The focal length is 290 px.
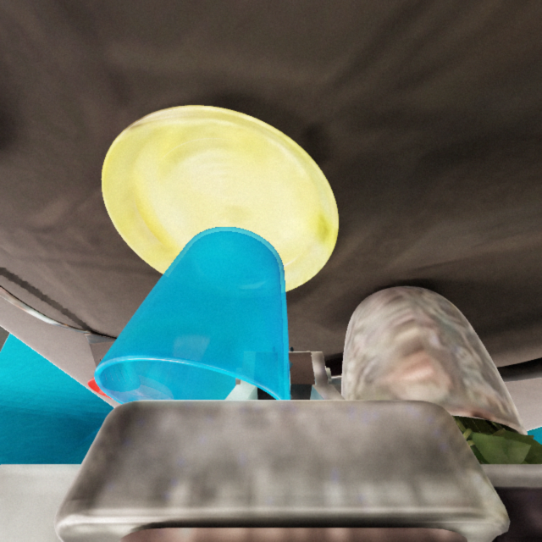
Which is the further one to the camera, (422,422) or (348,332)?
(348,332)

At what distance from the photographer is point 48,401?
0.925 meters

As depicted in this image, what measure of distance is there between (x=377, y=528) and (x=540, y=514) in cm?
3.4

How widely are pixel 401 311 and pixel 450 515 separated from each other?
213mm

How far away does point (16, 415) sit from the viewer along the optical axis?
0.891m

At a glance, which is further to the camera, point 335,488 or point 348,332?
point 348,332

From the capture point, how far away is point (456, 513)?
0.168ft

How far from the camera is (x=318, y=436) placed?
0.062m

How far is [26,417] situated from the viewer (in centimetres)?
88.6

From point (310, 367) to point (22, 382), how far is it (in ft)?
4.082

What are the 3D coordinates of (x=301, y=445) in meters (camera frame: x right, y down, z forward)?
(0.007, 0.037, 0.060)

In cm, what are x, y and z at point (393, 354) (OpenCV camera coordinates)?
(9.5, 6.5, 22.3)

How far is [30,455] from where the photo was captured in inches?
31.59

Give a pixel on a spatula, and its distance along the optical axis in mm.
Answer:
[102,346], 478 mm

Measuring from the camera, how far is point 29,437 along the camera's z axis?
2.757 feet

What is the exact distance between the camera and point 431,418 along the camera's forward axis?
0.066m

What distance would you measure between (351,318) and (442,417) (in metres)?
0.232

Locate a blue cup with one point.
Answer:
(186, 329)

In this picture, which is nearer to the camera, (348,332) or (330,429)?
(330,429)
